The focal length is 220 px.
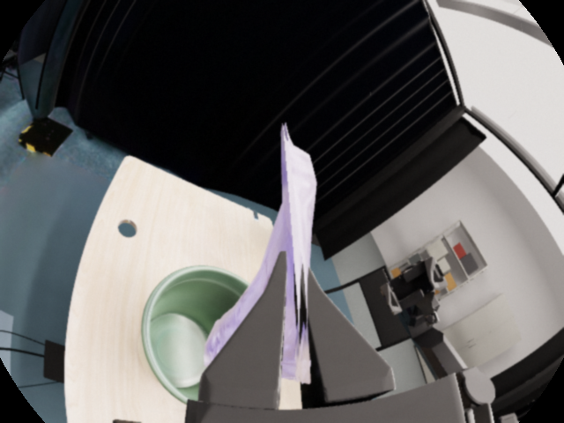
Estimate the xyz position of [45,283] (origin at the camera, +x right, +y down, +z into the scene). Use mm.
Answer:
(-1017, 309, 502)

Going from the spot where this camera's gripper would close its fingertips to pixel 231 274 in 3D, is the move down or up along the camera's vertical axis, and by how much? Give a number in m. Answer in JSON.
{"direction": "down", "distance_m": 0.074}

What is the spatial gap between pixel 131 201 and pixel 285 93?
111.4 cm

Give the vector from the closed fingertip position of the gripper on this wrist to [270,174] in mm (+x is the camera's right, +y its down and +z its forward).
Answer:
(-97, -331, 1700)

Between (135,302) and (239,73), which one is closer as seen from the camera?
(135,302)

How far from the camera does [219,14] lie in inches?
31.32

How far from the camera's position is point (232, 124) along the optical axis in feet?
4.361

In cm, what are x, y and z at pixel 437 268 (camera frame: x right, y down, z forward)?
(29.0, 10.6, 32.7)

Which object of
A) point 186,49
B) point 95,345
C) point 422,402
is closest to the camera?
point 422,402

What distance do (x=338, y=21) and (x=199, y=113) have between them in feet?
3.343

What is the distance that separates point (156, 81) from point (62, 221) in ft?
3.087

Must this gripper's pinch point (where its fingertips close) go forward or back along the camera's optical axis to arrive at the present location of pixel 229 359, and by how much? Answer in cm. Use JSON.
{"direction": "back", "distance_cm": 6.7}

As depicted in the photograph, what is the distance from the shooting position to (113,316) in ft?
0.955

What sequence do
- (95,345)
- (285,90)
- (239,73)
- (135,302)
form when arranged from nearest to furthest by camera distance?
(95,345)
(135,302)
(239,73)
(285,90)

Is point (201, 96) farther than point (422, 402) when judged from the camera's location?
Yes

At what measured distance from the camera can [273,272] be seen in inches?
3.51

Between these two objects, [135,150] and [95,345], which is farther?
[135,150]

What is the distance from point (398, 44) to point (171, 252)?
1779mm

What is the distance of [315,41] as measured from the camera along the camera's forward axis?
3.219 ft

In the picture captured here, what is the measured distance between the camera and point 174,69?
979mm

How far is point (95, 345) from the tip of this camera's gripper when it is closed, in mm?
409

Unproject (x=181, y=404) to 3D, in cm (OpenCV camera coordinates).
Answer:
(-19.0, 36.6, 26.8)

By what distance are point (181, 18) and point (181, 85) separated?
409 millimetres

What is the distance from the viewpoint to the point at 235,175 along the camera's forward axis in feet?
5.561

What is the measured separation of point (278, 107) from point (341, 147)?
734mm

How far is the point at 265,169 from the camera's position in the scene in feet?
5.816

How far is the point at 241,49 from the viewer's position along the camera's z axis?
3.200 ft
